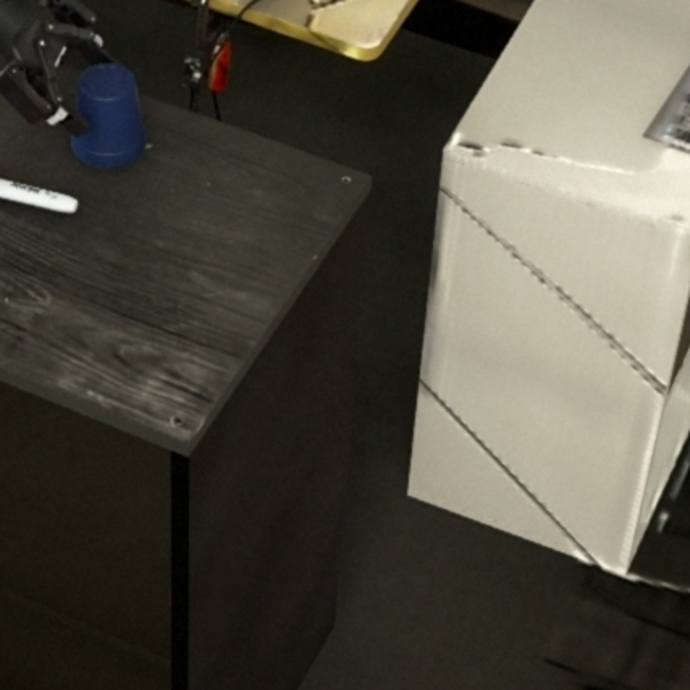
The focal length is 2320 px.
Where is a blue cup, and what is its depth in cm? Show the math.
Position in the image: (118, 146)
Endpoints: (108, 63), (108, 168)
Apparent size = 168 - 63 = 105 px
True size ~ 10.4 cm
Distance = focal length * true size / apparent size = 2320 * 10.4 / 105 = 229.8 cm
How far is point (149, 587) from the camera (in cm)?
223.9
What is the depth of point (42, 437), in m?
2.155
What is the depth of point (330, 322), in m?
2.348
